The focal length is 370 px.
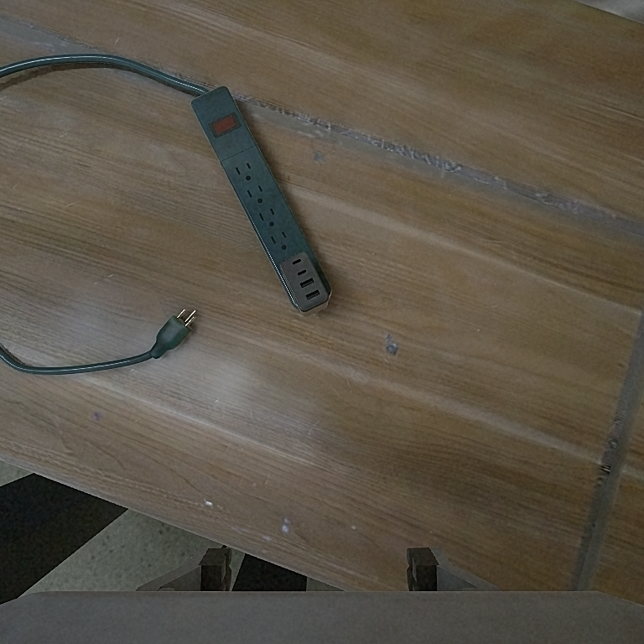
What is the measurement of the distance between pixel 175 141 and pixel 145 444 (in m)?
0.347

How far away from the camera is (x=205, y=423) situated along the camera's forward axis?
1.328 ft

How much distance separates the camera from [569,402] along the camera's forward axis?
412 mm

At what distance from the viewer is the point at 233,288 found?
1.377 feet

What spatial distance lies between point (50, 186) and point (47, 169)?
0.069 feet

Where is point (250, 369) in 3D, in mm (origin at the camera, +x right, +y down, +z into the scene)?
(-80, 53, 411)

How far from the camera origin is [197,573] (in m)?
0.147

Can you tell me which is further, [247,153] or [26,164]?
[26,164]

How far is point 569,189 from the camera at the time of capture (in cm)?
43.6

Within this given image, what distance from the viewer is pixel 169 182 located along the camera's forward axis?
0.431m

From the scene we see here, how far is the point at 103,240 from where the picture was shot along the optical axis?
423 millimetres

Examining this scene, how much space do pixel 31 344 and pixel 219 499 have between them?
0.269m

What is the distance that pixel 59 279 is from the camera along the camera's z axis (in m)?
0.418

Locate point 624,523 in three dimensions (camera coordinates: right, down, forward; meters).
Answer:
(0.327, 0.218, 0.400)

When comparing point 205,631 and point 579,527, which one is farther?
point 579,527

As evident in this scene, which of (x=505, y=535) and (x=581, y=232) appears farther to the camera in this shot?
(x=581, y=232)

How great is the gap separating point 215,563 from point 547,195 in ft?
1.593

